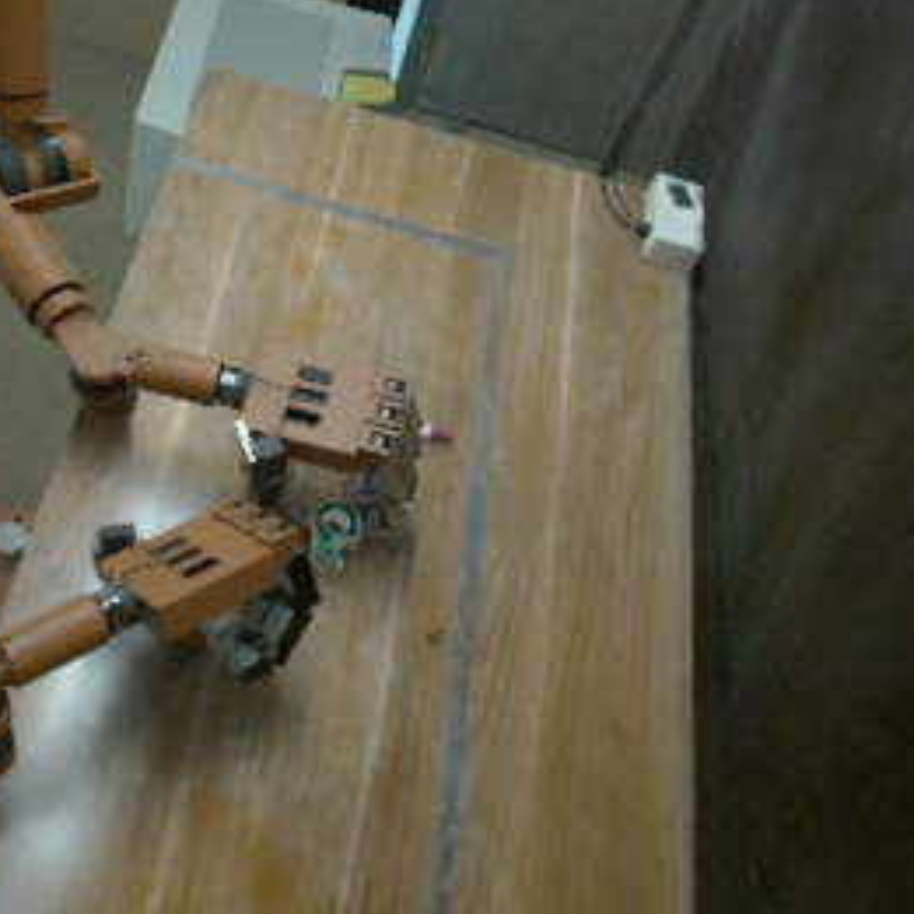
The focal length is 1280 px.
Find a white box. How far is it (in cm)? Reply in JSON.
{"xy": [681, 197], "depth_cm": 180.8}
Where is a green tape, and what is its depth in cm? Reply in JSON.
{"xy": [320, 544], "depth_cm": 136.8}
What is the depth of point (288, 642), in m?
1.204
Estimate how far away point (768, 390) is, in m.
1.496
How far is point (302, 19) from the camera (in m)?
2.851
